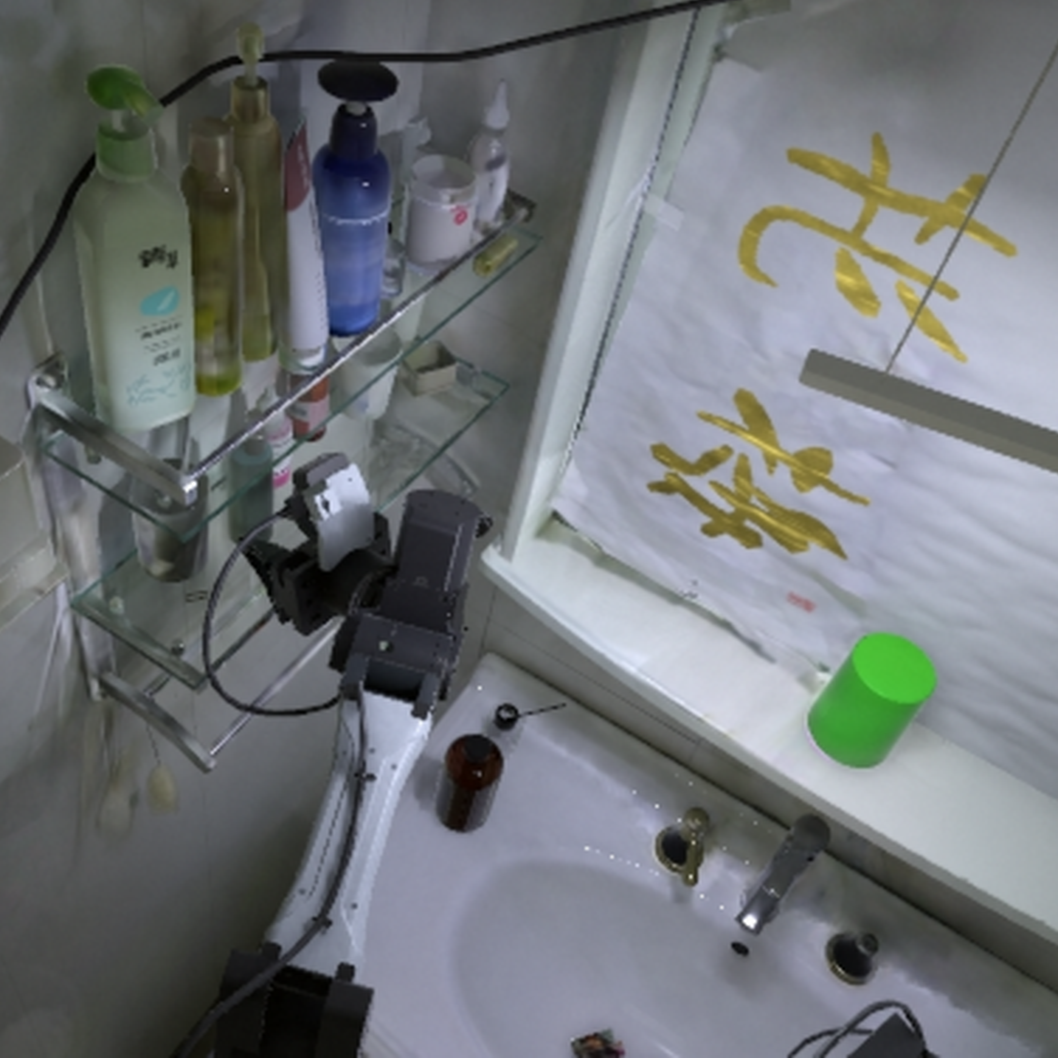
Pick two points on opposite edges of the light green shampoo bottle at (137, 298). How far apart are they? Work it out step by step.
True span: about 7.0 cm
Opposite edges: (84, 305), (190, 293)
Apparent span = sqrt((190 - 84)^2 + (305 - 293)^2) = 107 px
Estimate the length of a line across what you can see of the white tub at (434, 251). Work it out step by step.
True span: about 6.0 cm
Opposite edges: (402, 224), (472, 236)
Apparent span = sqrt((472 - 402)^2 + (236 - 224)^2) = 71 px
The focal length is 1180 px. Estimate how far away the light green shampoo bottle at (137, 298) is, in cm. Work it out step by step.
Depth = focal length * true span / apparent span = 1180 * 7.0 / 107 = 77.2 cm
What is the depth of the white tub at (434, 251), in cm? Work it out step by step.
Depth = focal length * true span / apparent span = 1180 * 6.0 / 71 = 99.7 cm
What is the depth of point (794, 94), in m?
0.87
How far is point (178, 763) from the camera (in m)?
1.37
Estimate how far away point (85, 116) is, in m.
0.73
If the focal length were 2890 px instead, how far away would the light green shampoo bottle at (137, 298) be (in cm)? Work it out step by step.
Depth = focal length * true span / apparent span = 2890 * 7.0 / 107 = 189.1 cm
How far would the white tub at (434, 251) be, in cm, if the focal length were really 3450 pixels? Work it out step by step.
Depth = focal length * true span / apparent span = 3450 * 6.0 / 71 = 291.5 cm
